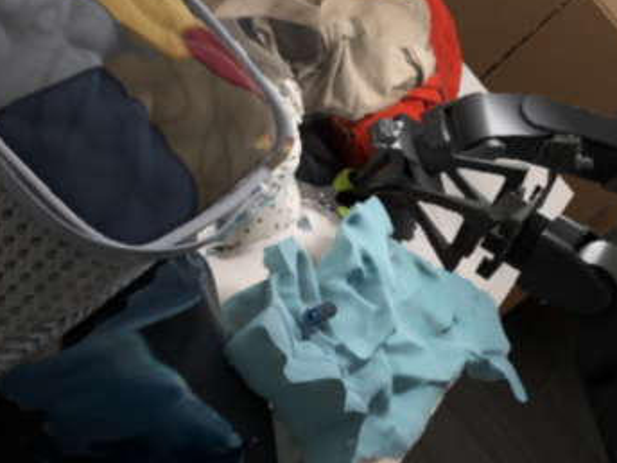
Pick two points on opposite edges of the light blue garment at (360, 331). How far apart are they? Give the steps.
True size ≈ 21.8 cm
Edges: (322, 255), (416, 439)
Apparent size = √((416 − 322)² + (439 − 255)²) = 207 px
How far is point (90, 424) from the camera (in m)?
1.015
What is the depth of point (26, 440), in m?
0.954
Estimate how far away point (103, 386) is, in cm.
103.9
